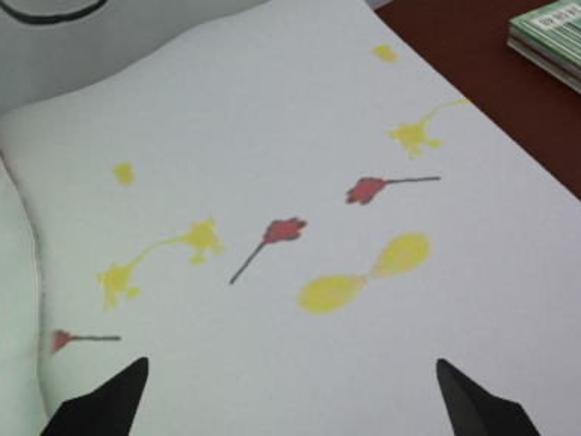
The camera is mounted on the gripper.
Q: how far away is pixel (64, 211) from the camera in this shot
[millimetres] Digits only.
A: 443
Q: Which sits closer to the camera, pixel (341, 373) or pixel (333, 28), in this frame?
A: pixel (341, 373)
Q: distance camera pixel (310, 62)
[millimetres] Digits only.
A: 481
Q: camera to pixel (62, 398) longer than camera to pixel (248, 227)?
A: No
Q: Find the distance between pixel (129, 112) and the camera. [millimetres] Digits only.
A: 483
